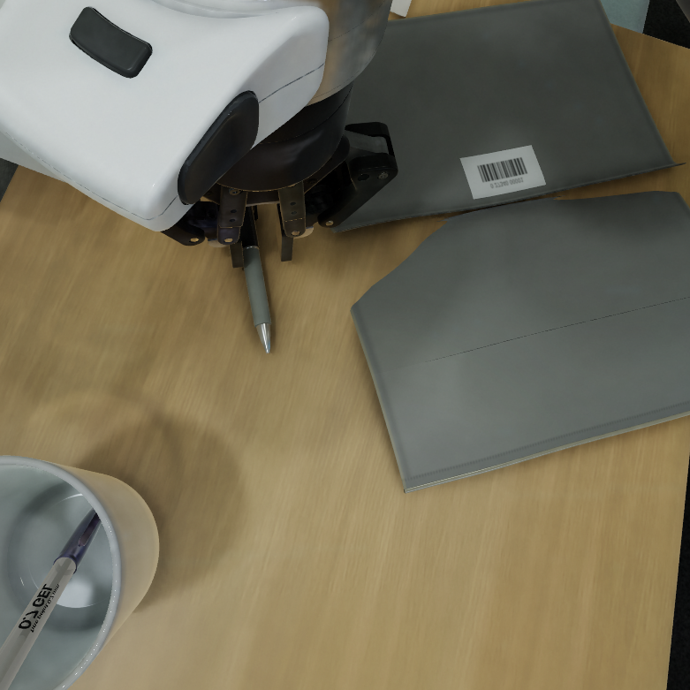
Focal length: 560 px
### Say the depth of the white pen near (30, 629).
About 0.207 m.

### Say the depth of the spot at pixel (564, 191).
About 0.419 m.

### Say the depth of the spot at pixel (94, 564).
About 0.298 m.

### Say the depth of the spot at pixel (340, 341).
About 0.361 m.

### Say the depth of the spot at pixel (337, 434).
About 0.346 m.

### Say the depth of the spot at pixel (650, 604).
About 0.352 m.

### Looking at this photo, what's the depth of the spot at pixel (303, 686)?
About 0.308 m.

